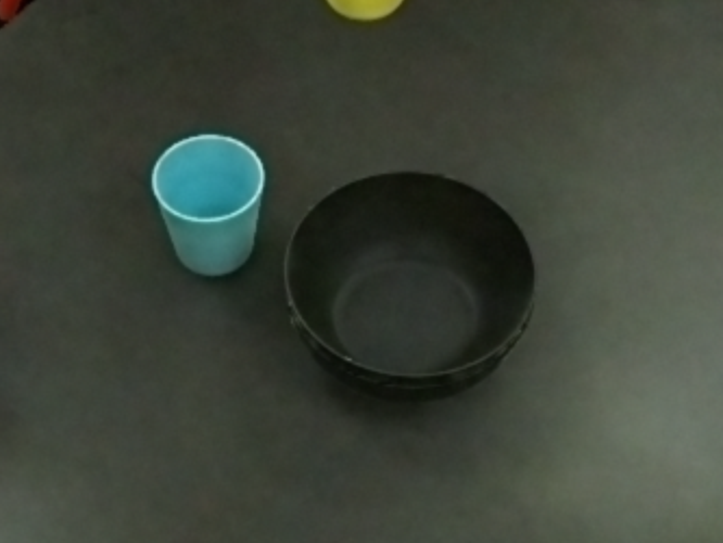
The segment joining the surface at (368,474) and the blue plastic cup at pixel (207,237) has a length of 0.196 m.
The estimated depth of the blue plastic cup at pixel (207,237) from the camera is 1.009 m.
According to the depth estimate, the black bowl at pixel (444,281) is 1.045 m from the camera.
